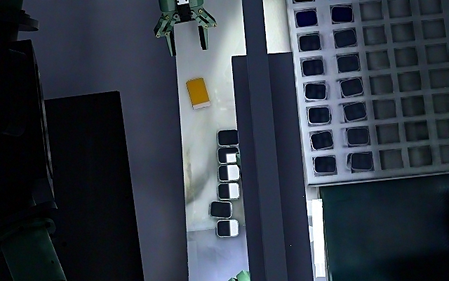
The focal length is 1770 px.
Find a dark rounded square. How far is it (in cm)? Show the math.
Location: (338, 15)
Endpoints: (331, 14), (352, 14)
Apparent size = 352 − 331 = 21 px
Real size ≈ 4.8 cm
Distance = focal length × real size / apparent size = 1770 × 4.8 / 21 = 404.6 cm
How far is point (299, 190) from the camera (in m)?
3.436
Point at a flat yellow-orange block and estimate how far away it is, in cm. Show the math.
Location: (200, 95)
Endpoints: (194, 79), (202, 107)
Apparent size = √((202 − 194)² + (107 − 79)²) = 29 px
Real size ≈ 6.6 cm
Distance = focal length × real size / apparent size = 1770 × 6.6 / 29 = 402.8 cm
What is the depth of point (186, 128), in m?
3.889
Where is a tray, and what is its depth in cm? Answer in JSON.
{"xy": [384, 33], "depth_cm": 387.8}
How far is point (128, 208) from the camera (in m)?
4.229
